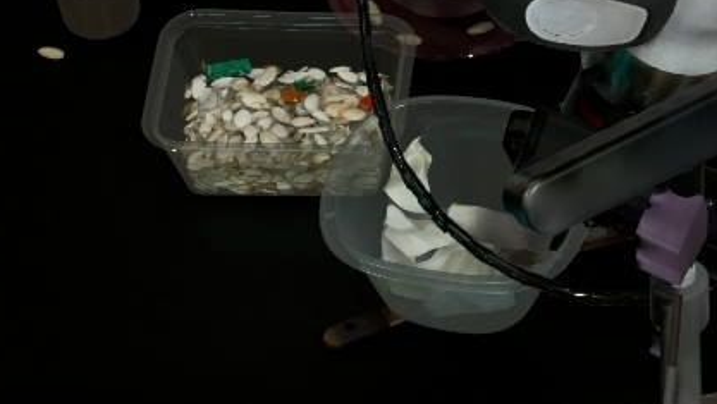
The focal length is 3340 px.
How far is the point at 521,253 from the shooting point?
7.022ft

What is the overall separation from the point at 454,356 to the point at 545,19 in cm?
40.1

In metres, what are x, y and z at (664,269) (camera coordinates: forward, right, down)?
(1.653, 0.151, 0.033)

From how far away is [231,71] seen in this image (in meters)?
2.378

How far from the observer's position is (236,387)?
2.228 m

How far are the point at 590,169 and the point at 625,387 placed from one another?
0.603 meters

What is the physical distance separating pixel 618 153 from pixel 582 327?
62.9 cm

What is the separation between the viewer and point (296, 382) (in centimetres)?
222.7

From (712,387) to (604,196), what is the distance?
1.962 feet

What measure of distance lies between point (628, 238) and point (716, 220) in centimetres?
32.0

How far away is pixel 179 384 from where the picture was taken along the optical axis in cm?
223.4

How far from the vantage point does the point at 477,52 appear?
2414 millimetres

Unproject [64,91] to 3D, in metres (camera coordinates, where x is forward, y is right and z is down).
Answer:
(2.436, -0.215, -0.080)

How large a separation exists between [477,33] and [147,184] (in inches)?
10.65

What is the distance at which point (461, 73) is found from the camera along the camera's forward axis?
2.417 m

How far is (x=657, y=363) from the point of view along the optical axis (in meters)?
2.214

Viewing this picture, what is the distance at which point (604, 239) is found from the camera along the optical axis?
2.279 m

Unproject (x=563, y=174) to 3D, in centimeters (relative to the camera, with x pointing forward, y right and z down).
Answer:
(161.4, 9.9, -1.3)
